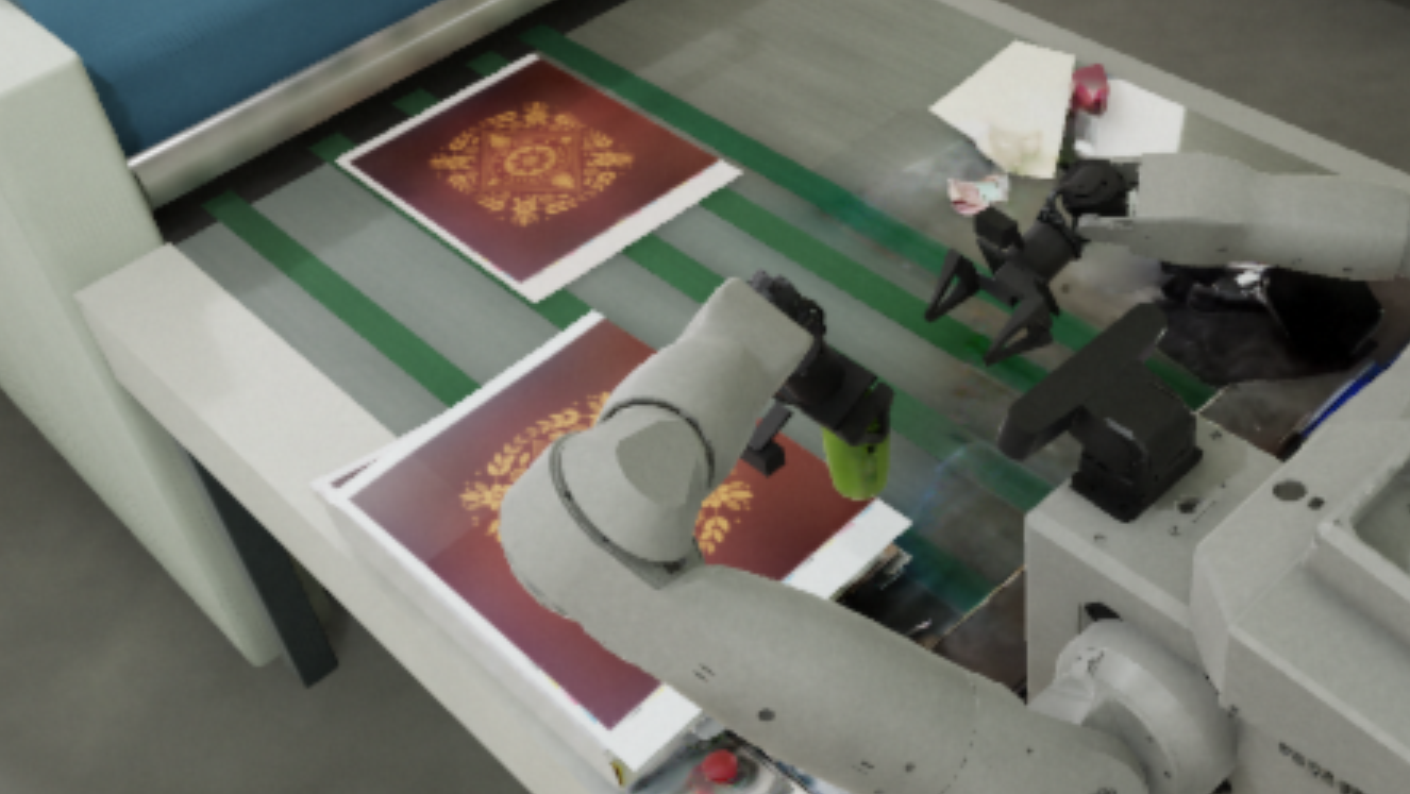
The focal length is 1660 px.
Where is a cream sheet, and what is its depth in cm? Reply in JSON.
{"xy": [1035, 90], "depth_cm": 251.5}
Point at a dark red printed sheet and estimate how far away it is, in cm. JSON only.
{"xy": [601, 164], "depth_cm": 250.4}
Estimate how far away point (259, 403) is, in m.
2.171
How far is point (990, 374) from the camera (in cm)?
209.5
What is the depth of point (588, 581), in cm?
104.1
